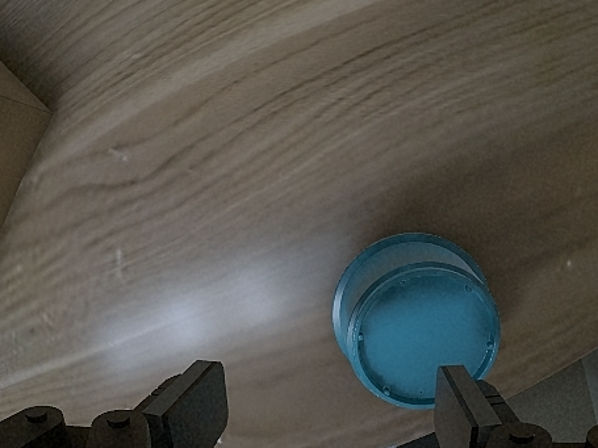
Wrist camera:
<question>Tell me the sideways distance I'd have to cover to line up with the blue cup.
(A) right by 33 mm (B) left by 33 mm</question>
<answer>(A) right by 33 mm</answer>
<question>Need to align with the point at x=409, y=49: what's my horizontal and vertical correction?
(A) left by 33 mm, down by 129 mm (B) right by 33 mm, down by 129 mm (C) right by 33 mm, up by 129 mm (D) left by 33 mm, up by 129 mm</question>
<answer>(C) right by 33 mm, up by 129 mm</answer>
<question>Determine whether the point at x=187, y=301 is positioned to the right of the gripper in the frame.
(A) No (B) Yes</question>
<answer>(A) No</answer>
